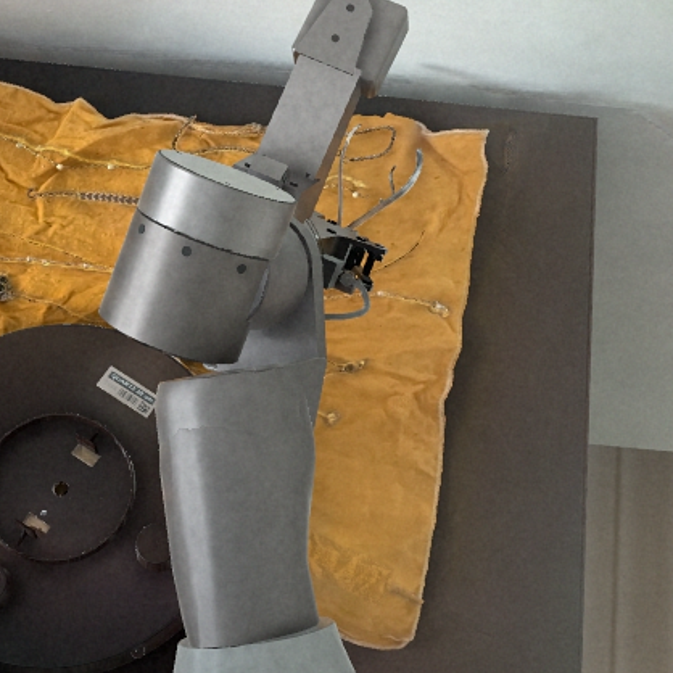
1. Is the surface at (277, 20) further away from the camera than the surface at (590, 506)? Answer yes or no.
No
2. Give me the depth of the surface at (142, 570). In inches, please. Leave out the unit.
41.3
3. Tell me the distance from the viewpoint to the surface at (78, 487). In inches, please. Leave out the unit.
42.0
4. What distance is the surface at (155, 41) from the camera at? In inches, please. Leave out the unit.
46.7
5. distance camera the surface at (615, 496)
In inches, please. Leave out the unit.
71.6
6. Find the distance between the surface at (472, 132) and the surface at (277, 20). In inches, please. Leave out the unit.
5.6
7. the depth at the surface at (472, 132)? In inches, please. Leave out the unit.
45.6
